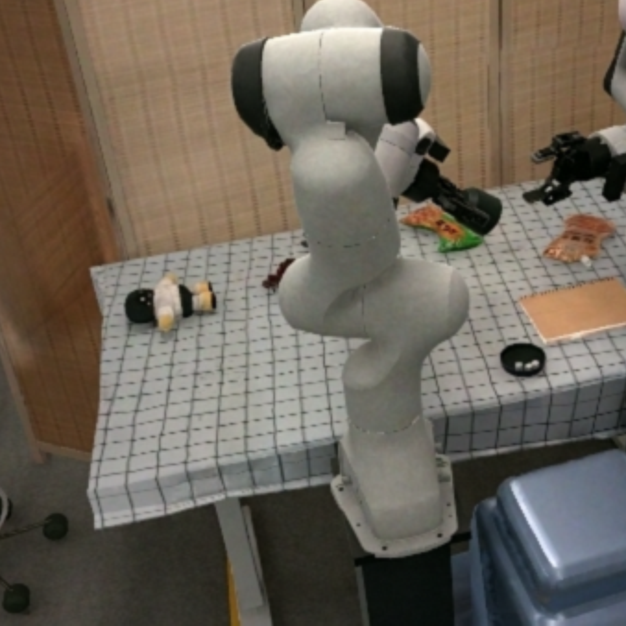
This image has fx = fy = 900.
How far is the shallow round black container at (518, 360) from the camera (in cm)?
158.5
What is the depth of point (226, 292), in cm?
186.4
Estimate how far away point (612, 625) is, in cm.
121.4
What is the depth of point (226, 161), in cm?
200.8
